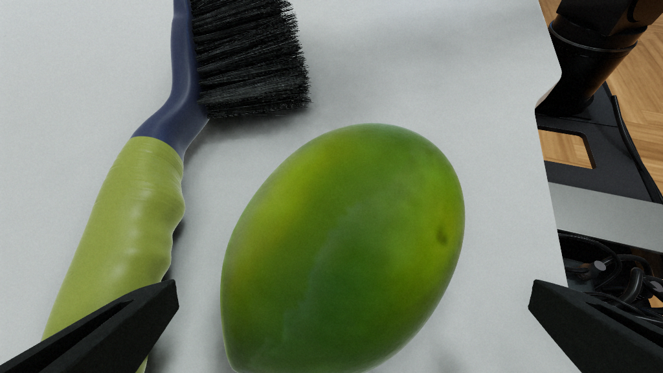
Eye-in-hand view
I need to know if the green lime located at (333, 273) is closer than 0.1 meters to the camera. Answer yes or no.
Yes.
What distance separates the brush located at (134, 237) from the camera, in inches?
4 inches.
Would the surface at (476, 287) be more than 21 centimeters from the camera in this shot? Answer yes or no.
No.
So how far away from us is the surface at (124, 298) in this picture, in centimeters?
6 centimeters.
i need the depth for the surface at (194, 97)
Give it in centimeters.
14 centimeters.
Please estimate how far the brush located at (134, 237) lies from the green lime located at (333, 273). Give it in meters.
0.08 meters.
